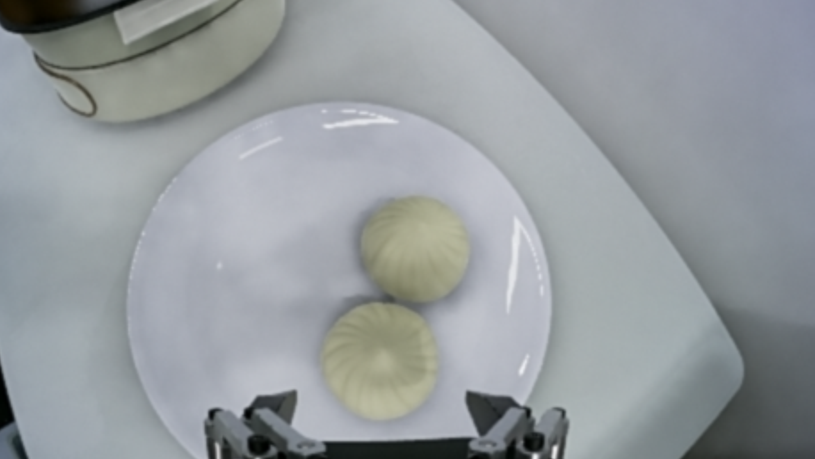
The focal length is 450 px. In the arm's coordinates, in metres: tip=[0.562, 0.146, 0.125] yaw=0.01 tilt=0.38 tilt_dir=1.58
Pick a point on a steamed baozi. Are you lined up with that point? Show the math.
Steamed baozi: pixel (399, 255)
Going straight down, the gripper lands at: (379, 397)
Offset right in the image ≈ 0.013 m
Offset up in the image ≈ 0.091 m
Image right, in the arm's axes = (cos(yaw), sin(yaw)) = (cos(0.01), sin(0.01)) = (1.000, 0.010)
Image up, in the arm's axes = (-sin(yaw), cos(yaw)) = (-0.010, 1.000)
Move = offset right * image right + offset up * image up = 0.013 * (1.000, 0.010) + 0.091 * (-0.010, 1.000) = (0.012, 0.091) m
Goal = tip + move = (0.562, 0.146) + (0.012, 0.091) = (0.574, 0.237) m
Distance to move = sqrt(0.012^2 + 0.091^2) = 0.092 m
Lined up (within 0.02 m)? 0.092 >= 0.02, so no
